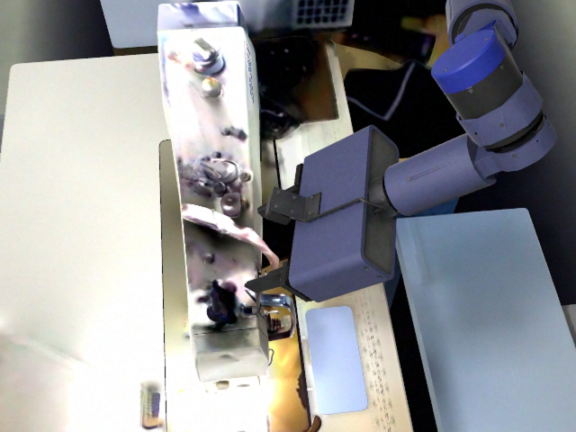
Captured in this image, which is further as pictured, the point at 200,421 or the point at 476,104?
the point at 200,421

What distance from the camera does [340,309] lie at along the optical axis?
3.416 feet

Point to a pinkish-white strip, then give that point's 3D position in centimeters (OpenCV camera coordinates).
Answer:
[245,231], at (-4.8, 1.8, 82.3)

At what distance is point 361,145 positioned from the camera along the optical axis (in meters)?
0.672

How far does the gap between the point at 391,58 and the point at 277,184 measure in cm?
47.1

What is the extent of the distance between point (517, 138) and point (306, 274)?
8.37 inches

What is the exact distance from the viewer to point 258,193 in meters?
0.886

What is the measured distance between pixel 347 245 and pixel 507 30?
247 millimetres

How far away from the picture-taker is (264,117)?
120.6 cm

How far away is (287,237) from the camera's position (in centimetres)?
109.4

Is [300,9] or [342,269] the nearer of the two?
[342,269]

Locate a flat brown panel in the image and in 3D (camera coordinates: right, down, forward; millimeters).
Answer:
[304, 98], at (28, -200, 1244)

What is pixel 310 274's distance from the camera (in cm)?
63.7

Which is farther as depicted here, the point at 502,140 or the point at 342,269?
the point at 342,269

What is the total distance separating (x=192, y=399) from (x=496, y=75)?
2.074 feet

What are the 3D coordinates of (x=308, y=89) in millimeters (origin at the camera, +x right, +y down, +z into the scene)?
(35, -217, 1254)

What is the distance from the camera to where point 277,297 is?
76.0 centimetres

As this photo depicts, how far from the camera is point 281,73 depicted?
4.084 feet

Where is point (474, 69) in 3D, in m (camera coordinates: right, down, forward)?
(0.132, -0.103, 0.516)
